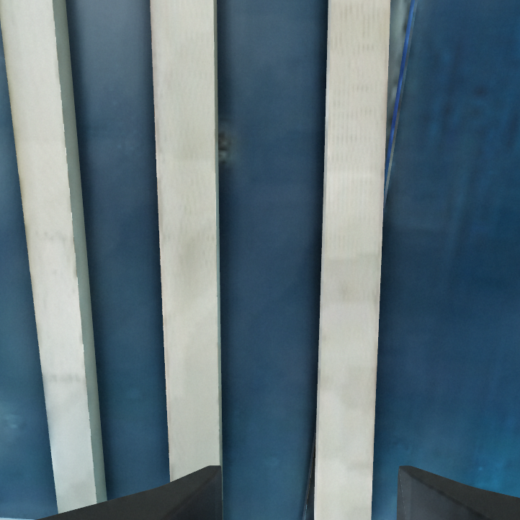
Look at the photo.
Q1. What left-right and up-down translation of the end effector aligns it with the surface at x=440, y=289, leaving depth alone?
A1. Move the gripper 5.2 cm to the right and 0.4 cm up.

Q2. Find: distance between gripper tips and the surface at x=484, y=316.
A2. roughly 15.7 cm

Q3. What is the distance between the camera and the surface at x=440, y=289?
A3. It's about 30.3 cm away.

